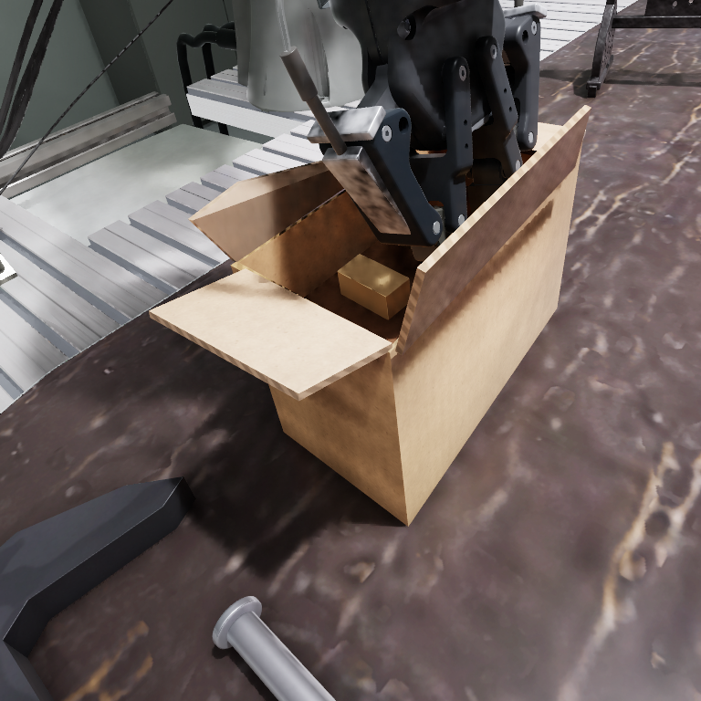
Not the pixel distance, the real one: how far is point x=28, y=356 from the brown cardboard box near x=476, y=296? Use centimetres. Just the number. 33.8
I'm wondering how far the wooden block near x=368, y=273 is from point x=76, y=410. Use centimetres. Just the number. 22.2
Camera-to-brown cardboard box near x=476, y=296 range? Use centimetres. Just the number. 25.7
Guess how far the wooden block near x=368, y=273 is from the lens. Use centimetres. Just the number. 28.5
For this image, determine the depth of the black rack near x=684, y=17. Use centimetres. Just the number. 58.7
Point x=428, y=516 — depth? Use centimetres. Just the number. 28.8
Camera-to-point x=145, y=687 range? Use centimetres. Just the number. 24.5
